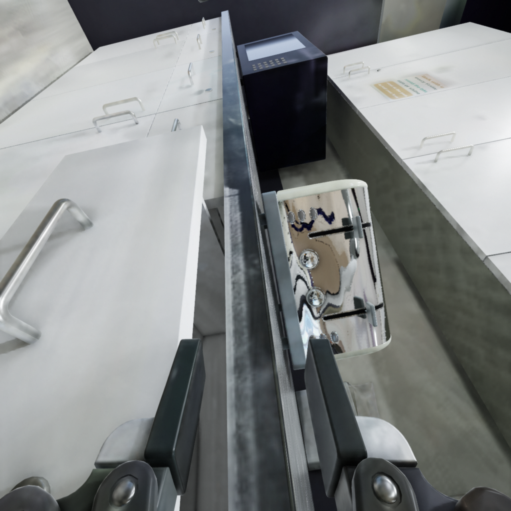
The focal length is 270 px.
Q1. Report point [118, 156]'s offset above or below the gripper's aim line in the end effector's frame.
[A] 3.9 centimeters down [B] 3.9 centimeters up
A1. B

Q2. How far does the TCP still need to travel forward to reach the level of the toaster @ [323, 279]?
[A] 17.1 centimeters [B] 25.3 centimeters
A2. B

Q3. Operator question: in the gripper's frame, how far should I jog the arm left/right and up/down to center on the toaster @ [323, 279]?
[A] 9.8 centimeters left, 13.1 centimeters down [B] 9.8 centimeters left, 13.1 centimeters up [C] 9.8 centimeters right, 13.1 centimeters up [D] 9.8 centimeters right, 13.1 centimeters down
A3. D

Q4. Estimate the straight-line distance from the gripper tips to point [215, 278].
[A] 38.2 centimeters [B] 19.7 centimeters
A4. A

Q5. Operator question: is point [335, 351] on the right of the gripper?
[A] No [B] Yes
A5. B

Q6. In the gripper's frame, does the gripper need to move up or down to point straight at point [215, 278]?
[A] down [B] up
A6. A

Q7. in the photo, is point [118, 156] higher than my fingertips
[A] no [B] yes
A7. B

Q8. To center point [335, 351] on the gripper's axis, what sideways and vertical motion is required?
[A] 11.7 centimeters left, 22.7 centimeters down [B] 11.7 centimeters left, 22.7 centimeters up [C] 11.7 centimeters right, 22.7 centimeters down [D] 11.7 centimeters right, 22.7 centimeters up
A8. C

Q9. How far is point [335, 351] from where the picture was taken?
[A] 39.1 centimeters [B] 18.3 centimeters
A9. A

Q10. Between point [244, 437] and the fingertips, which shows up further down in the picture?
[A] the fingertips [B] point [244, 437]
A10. B

